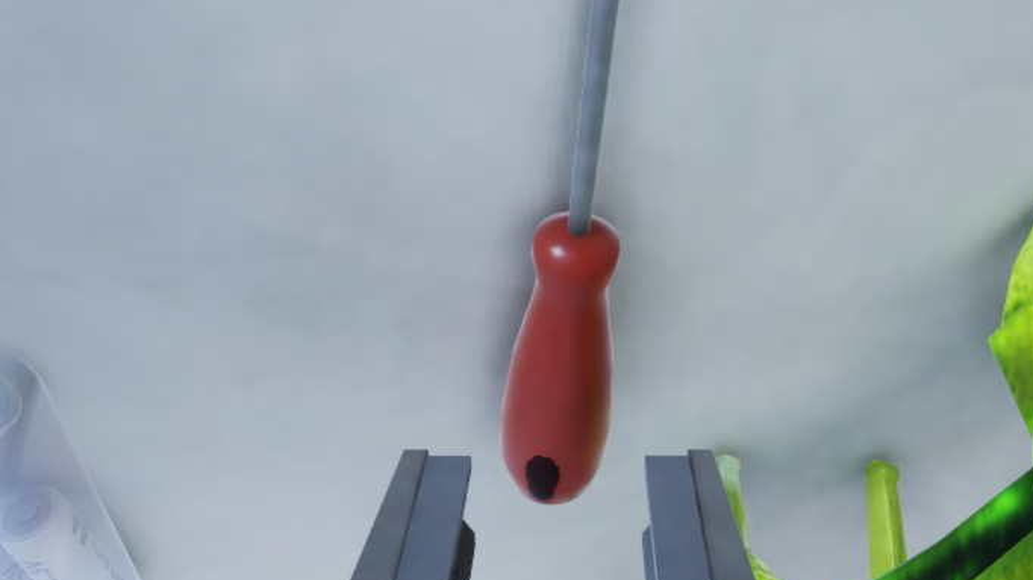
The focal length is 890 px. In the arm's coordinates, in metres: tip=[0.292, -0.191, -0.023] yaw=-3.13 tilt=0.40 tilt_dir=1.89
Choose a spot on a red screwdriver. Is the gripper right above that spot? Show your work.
Red screwdriver: at (571, 427)
Going straight down, the gripper lands at: (545, 389)
Offset right in the image ~ 0.005 m
Offset up in the image ~ -0.010 m
Image right, in the arm's axes = (cos(yaw), sin(yaw)) = (cos(-3.13), sin(-3.13)) = (-1.000, -0.012)
Image up, in the arm's axes = (-sin(yaw), cos(yaw)) = (0.012, -1.000)
Move = offset right * image right + offset up * image up = 0.005 * (-1.000, -0.012) + (-0.010) * (0.012, -1.000) = (-0.005, 0.010) m
Goal = tip + move = (0.292, -0.191) + (-0.005, 0.010) = (0.287, -0.181) m
Length of the move = sqrt((-0.005)**2 + 0.010**2) = 0.011 m
Lined up (within 0.02 m)? 0.011 < 0.02, so yes
